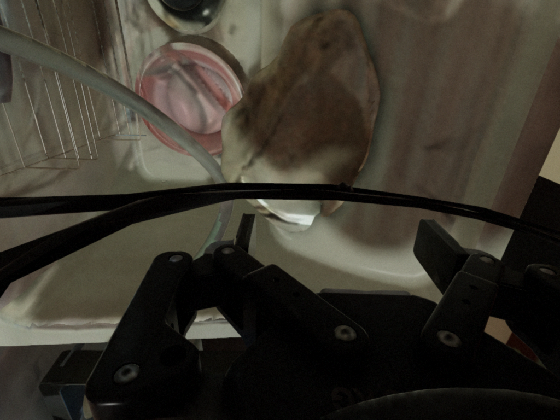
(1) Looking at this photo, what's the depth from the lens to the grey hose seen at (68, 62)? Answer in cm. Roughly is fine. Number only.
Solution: 21
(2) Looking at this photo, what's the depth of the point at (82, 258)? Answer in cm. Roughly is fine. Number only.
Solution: 34
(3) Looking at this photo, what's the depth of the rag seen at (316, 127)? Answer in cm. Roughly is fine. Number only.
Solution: 26
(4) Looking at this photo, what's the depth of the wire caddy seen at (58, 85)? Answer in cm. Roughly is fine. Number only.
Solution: 25
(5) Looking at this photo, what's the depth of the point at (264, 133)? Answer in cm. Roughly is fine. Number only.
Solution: 27
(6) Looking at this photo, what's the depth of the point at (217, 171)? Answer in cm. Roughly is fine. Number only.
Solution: 32
